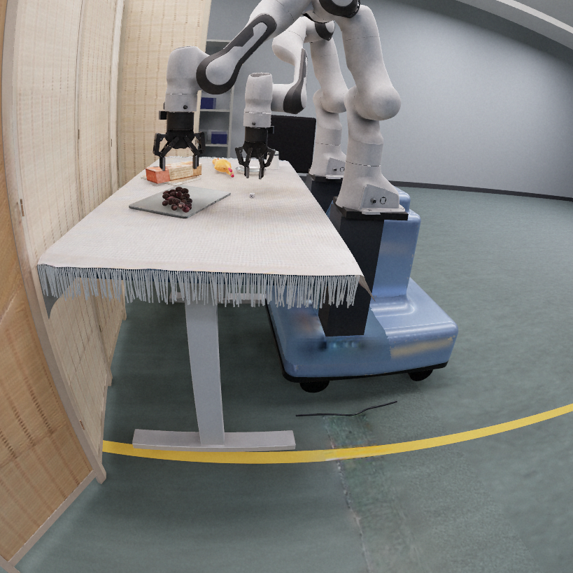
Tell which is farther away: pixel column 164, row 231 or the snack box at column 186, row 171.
The snack box at column 186, row 171.
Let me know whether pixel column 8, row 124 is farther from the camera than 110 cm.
No.
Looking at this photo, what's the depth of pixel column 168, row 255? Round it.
76 cm.
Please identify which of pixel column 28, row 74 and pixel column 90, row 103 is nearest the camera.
Pixel column 28, row 74.
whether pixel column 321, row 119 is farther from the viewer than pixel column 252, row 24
Yes.
